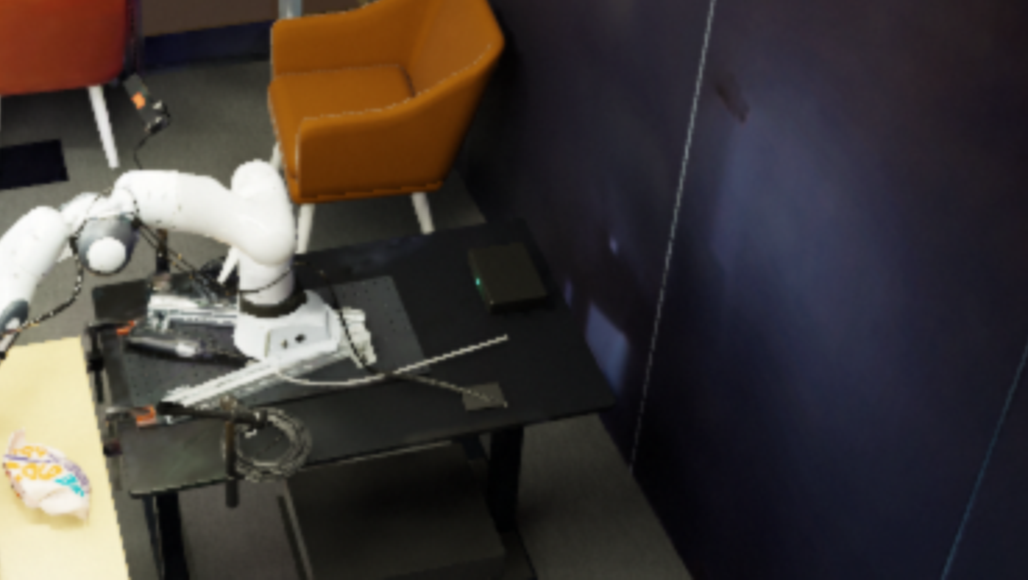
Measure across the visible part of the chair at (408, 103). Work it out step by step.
Actual size ≈ 63.4 cm
Edge pixels: (276, 141), (492, 80)
Size in pixels = √((492 - 276)² + (141 - 80)²) = 224 px
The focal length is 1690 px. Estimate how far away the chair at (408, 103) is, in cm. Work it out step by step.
Depth = focal length × actual size / size in pixels = 1690 × 63.4 / 224 = 478.3 cm
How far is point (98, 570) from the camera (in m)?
3.111
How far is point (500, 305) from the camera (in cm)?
361.8
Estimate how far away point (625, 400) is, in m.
4.228
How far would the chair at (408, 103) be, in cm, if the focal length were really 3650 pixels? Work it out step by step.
Depth = focal length × actual size / size in pixels = 3650 × 63.4 / 224 = 1033.1 cm
